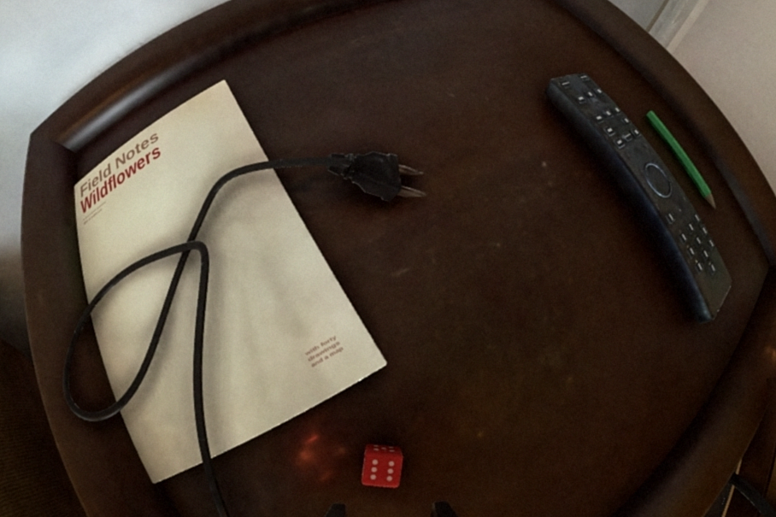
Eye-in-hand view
The side of the gripper that the green pencil is on is the right.
The tool-frame vertical offset from the gripper line to the black remote control seen at (574, 99) comes out to 15 cm up.
Depth-wise, along the approach, the red die lies in front of the fingers by 2 cm.
In the left-right direction, the black remote control seen at (574, 99) is displaced from the claw by 11 cm to the right.
Your fingertips get to the black cable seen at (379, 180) if you move the hand 0 cm to the left, 9 cm up and 8 cm forward.
For the fingers to line up with the spot at (478, 74), the hand should shift 6 cm to the right.
The side offset from the fingertips to the spot at (633, 284) works out to 13 cm to the right.
